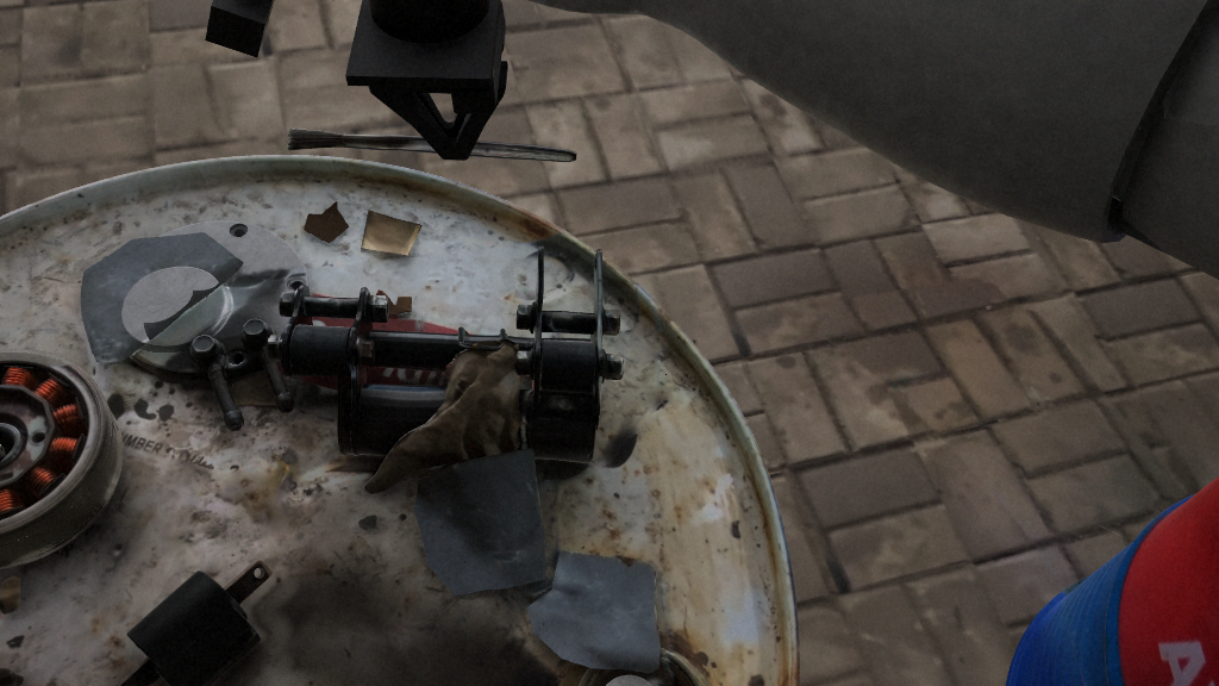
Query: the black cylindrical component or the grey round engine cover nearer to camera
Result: the black cylindrical component
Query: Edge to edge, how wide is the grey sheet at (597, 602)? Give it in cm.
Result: approx. 6.8cm
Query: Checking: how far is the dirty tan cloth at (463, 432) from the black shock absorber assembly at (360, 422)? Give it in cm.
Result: approx. 5.8cm
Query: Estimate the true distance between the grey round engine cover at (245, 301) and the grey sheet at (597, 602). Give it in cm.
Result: approx. 28.7cm
